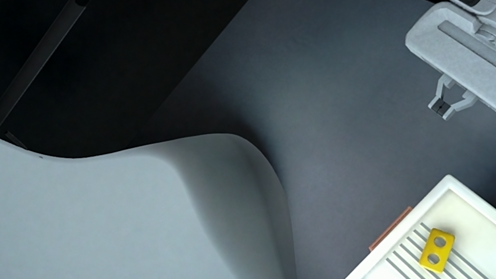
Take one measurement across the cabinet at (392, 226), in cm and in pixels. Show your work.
True size ≈ 7.0 cm
Edges: (370, 249), (411, 207)
Apparent size = √((411 - 370)² + (249 - 207)²) = 59 px
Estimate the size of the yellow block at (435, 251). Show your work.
True size ≈ 4.5 cm
Edges: (429, 269), (444, 231)
Apparent size = √((444 - 429)² + (269 - 231)²) = 41 px
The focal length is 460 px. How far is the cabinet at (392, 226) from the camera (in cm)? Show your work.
Distance = focal length × true size / apparent size = 460 × 7.0 / 59 = 54.6 cm
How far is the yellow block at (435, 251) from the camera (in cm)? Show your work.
Distance = focal length × true size / apparent size = 460 × 4.5 / 41 = 50.5 cm
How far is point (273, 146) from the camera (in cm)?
81.1
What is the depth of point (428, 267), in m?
0.499
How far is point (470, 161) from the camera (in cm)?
70.6
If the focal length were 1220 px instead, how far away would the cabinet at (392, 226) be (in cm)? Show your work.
Distance = focal length × true size / apparent size = 1220 × 7.0 / 59 = 144.7 cm
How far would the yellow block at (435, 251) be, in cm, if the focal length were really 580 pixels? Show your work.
Distance = focal length × true size / apparent size = 580 × 4.5 / 41 = 63.7 cm
